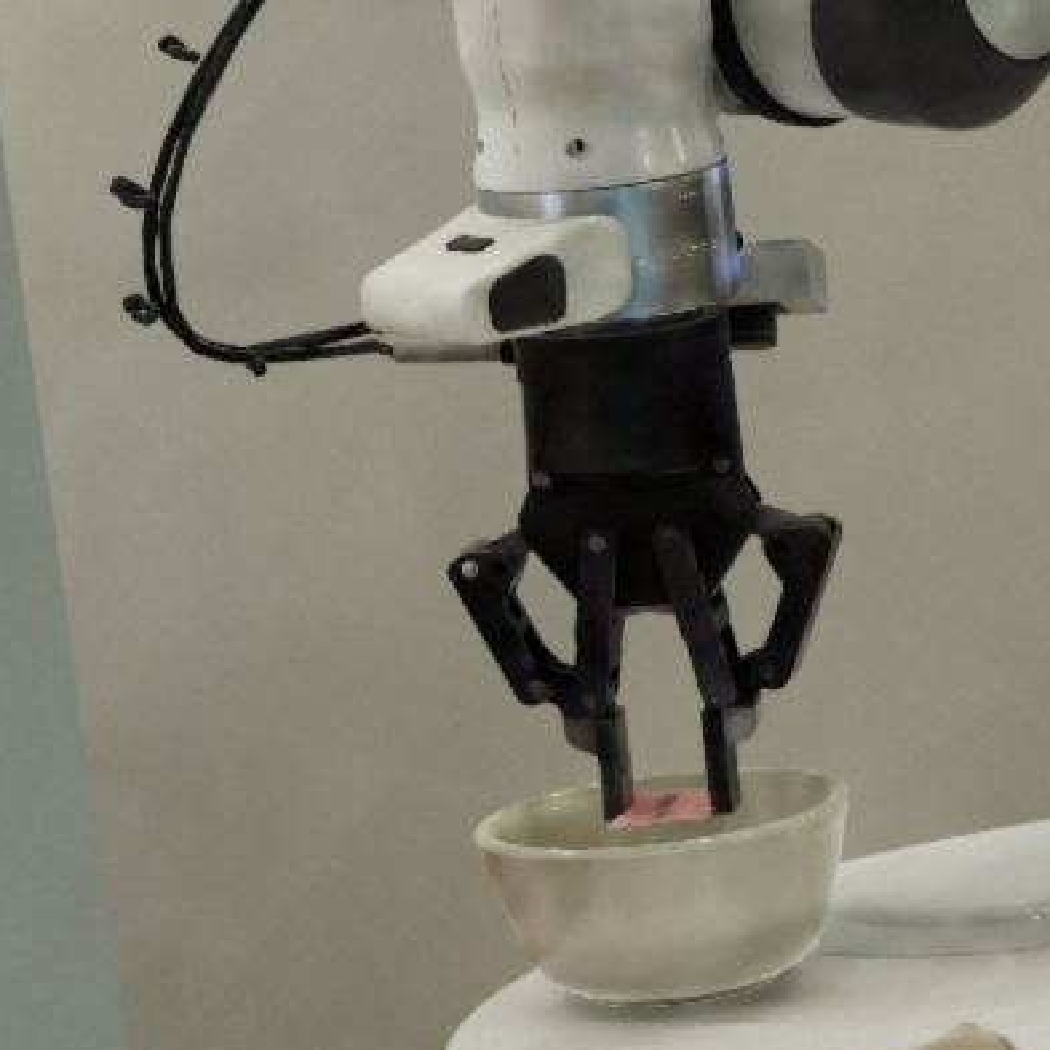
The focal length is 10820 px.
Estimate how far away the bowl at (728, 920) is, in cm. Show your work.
Actual size ~ 11.6 cm
Edge pixels: (502, 908), (836, 872)
Size in pixels = sqrt((836 - 502)**2 + (908 - 872)**2) = 336 px
Distance from the camera = focal length * actual size / size in pixels = 10820 * 11.6 / 336 = 373.5 cm
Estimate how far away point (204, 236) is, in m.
4.82
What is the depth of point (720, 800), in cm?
376.8
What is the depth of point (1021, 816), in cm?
528.6
